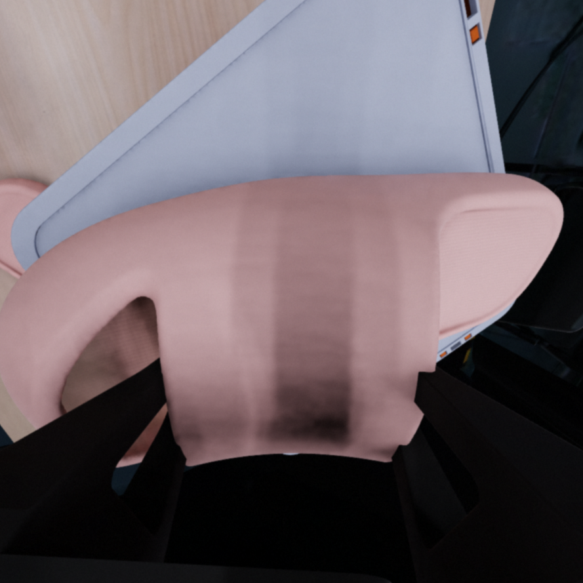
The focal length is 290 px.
Query: Find the depth of pixel 183,384. Report lengths in millimeters. Digits only.
Result: 78
Query: From pixel 578,185, how far is pixel 156,391? Report lengths in millimeters. Digits only.
Result: 1293
Query: Depth to pixel 578,185, please. Report lengths in millimeters. Digits only.
Result: 938
Query: camera-to-pixel 196,444 minus camera-to-pixel 323,576? Report lengths in millimeters. Digits only.
Result: 57
Query: How much distance separates the camera from pixel 467,423? Report lengths in millimeters. Digits only.
Result: 58
Query: I'd like to know the distance between pixel 467,423 and pixel 323,576. Report lengths in millimeters. Digits only.
Result: 40
Query: Depth of pixel 311,334 from the viewer? Report lengths in millimeters. Digits only.
Result: 78
Query: Pixel 156,391 — depth? Report lengths in millimeters. Digits only.
Result: 74
